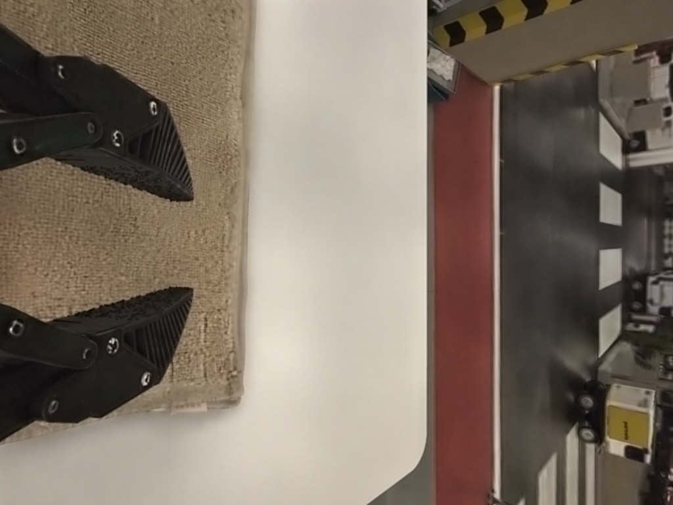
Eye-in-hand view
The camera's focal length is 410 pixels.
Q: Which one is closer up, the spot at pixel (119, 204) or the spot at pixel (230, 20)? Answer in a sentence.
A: The spot at pixel (119, 204) is closer to the camera.
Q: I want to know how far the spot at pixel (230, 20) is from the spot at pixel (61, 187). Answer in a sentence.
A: The distance is about 0.177 m.
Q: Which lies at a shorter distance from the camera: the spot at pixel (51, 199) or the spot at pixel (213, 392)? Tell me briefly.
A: the spot at pixel (51, 199)
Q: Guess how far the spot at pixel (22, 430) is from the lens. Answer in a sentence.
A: It's 0.206 m away.
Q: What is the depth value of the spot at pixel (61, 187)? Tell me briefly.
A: About 0.230 m from the camera.
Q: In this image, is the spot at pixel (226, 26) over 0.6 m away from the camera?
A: nope
